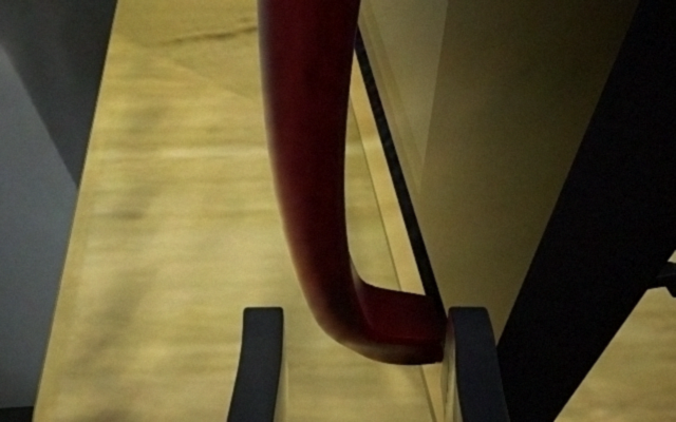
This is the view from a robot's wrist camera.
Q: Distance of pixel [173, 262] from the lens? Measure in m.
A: The camera is 0.325 m from pixel [173, 262].
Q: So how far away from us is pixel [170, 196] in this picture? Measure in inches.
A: Around 13.6 in.
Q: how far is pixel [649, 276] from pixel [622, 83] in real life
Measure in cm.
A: roughly 5.9 cm
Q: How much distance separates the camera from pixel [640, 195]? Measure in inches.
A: I'd say 4.3 in.
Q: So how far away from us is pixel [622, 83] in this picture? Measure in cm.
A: Approximately 8.7 cm.
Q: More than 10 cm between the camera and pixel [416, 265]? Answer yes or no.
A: yes
